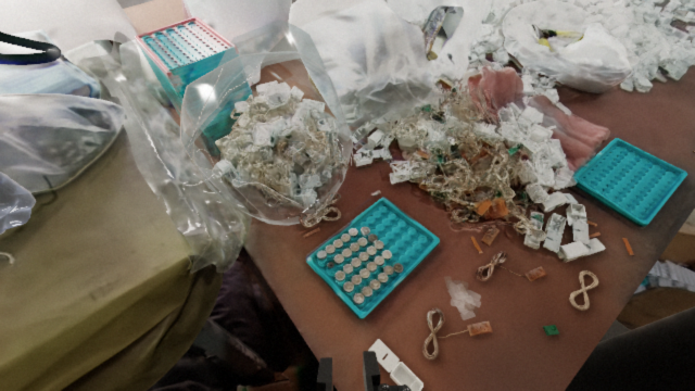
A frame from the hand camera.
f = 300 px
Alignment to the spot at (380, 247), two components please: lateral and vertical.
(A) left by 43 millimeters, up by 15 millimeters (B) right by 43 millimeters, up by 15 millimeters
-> (B) right by 43 millimeters, up by 15 millimeters
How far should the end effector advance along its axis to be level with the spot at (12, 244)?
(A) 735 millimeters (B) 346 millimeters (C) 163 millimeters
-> (C) 163 millimeters
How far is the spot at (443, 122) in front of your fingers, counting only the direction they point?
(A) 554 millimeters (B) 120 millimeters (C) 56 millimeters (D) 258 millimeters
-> (D) 258 millimeters
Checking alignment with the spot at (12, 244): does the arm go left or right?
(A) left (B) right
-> (A) left
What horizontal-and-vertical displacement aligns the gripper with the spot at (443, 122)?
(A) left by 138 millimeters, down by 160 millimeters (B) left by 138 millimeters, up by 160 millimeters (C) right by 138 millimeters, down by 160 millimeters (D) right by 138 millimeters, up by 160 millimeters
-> (D) right by 138 millimeters, up by 160 millimeters
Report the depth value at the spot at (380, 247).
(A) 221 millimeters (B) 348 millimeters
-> (B) 348 millimeters
